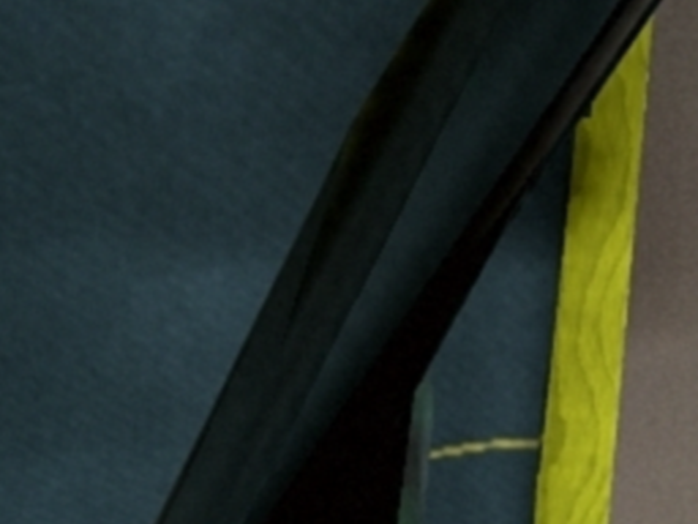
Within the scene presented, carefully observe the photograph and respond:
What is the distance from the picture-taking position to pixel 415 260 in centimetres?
2.5

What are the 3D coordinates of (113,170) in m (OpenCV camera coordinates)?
(-0.034, -0.014, 0.159)

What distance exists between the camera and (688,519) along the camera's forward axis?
0.348m

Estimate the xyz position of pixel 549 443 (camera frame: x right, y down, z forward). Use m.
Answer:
(0.038, 0.034, 0.197)

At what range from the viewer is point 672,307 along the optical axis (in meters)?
0.287

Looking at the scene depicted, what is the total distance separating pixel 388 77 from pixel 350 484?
12 millimetres

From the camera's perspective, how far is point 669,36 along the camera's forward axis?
9.11 inches

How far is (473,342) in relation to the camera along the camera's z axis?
0.175 m

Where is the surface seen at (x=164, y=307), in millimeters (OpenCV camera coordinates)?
(-29, 7, 176)

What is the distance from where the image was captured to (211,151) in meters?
0.155

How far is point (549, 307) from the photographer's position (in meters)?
0.168

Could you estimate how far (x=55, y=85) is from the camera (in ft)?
0.493

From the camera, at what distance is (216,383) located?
187 mm
